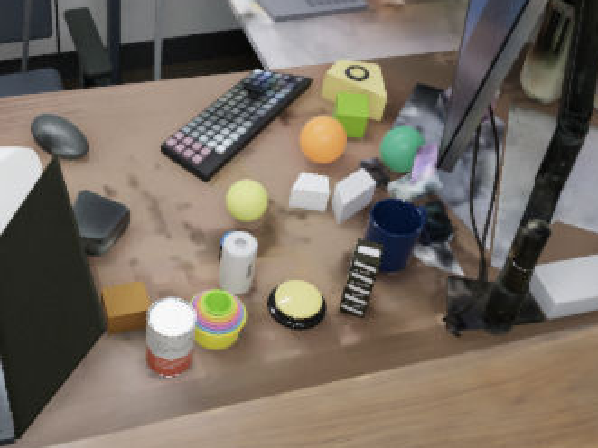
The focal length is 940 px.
distance the computer monitor @ column 504, row 4 to the white flat box @ column 569, row 277	0.41m
sensor-to-computer monitor @ column 504, row 4 distance	1.41m
the surface at column 524, row 6 depth value	1.27m
range to the dark blue mug @ column 400, row 230	1.50m
